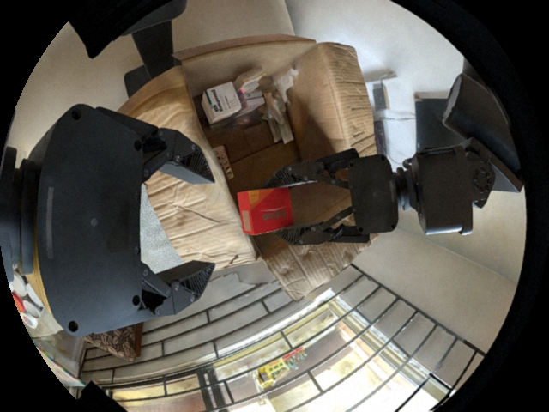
Input: The beige box at x=239, y=82 is how far from the camera?
Output: 31.9 cm
Input: Point x=179, y=201 is how far from the camera?
Output: 27.9 cm
Input: The packet at x=280, y=131 is how far from the camera?
Output: 51.4 cm
Input: The small red medicine box at x=256, y=204 is how far from the camera?
Output: 23.0 cm
Input: Point x=351, y=82 is how far from the camera?
Output: 34.2 cm
Input: Point x=174, y=284 is how far from the camera?
Output: 10.9 cm
